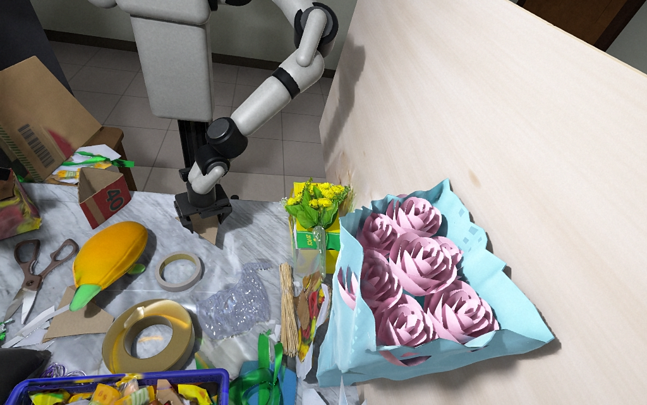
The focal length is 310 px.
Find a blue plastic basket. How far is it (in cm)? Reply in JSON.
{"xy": [223, 400], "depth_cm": 49.7}
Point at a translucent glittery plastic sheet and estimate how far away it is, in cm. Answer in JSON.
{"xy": [235, 319], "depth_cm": 64.4}
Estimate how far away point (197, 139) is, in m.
1.121
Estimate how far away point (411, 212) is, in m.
0.367
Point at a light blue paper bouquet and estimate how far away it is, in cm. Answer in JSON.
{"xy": [451, 313], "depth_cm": 28.0}
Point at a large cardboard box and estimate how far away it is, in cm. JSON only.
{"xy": [50, 125], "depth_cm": 87.2}
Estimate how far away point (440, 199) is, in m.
0.406
